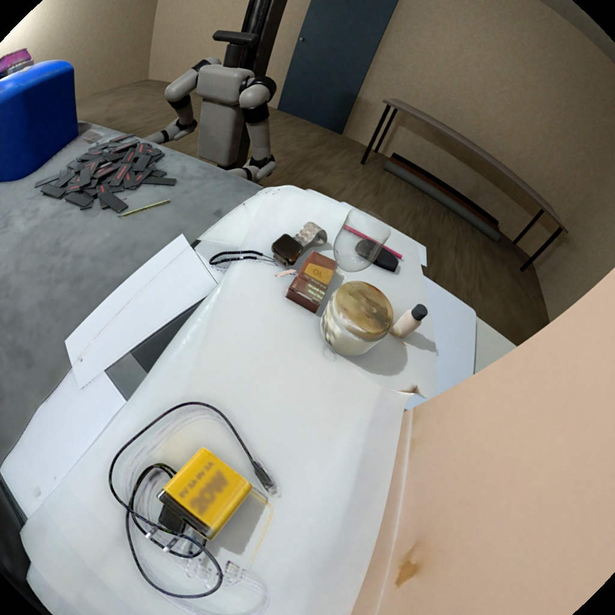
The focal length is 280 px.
Between the white paper offcut at (128, 304) and the spot at (379, 486), the greater distance from the camera belongs to the white paper offcut at (128, 304).
The real-world distance between the clear tumbler at (372, 234) and the jar at (369, 309) is approximately 13.5 centimetres.
Between the spot at (490, 487) and the cigarette pack at (320, 274), the more distant from the lens is the cigarette pack at (320, 274).
Checking the clear tumbler at (372, 234) against the jar at (369, 309), the one with less depth is the jar.
From the lens, the yellow charger at (218, 485) is about 16.9 centimetres away.
Seen from the camera, the spot at (529, 362) lies at a depth of 13.1 centimetres.
The depth of the spot at (434, 402) is 21.9 centimetres.
The estimated depth of the spot at (330, 590) from the camera is 10.6 centimetres.
